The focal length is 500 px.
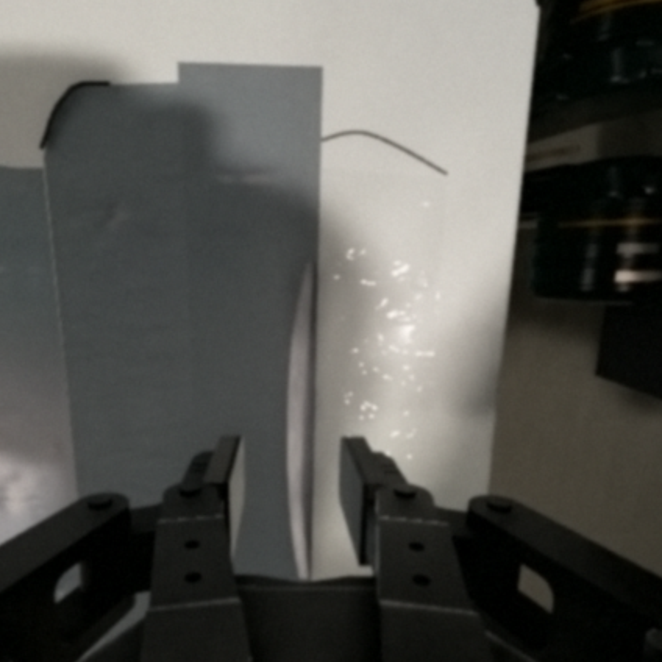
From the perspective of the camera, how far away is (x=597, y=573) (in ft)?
0.278

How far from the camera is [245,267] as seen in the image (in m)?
0.188

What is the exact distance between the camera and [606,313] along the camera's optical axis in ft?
3.268

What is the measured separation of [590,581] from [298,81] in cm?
16.8

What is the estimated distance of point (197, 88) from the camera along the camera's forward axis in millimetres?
178

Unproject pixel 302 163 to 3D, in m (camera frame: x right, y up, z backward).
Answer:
(-0.012, 0.058, -0.186)

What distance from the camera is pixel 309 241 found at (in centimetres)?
19.0

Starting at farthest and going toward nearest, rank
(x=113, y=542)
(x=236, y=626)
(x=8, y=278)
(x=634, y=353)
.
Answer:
(x=634, y=353) > (x=8, y=278) > (x=113, y=542) > (x=236, y=626)

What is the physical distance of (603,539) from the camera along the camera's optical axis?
107.4cm

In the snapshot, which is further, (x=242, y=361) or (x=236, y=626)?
(x=242, y=361)

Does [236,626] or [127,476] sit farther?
[127,476]

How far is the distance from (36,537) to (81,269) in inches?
4.77

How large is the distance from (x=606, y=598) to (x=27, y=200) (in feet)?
0.657

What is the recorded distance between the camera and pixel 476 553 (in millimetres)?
103

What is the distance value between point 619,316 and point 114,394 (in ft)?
3.174

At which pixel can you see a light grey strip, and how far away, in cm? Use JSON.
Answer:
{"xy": [302, 359], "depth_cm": 19.3}

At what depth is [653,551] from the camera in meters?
1.091

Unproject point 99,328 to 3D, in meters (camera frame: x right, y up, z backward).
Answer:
(-0.090, 0.001, -0.184)
